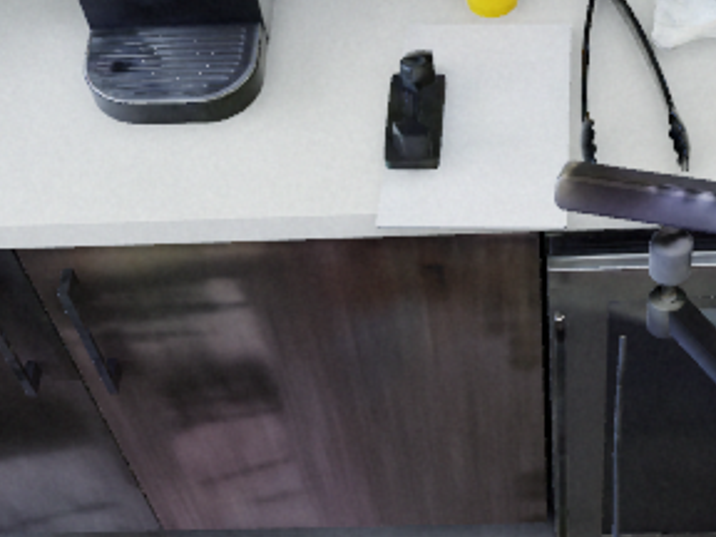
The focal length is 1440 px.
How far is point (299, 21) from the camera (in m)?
1.692
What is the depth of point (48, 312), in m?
1.701
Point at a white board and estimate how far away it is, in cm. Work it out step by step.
Position in the image: (468, 160)
Edges: (385, 124), (568, 128)
Size in the image = √((568 − 385)² + (128 − 124)²) = 183 px
True size ≈ 20.0 cm
Depth = focal length × true size / size in the image = 1440 × 20.0 / 183 = 157.4 cm
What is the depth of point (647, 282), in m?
1.550
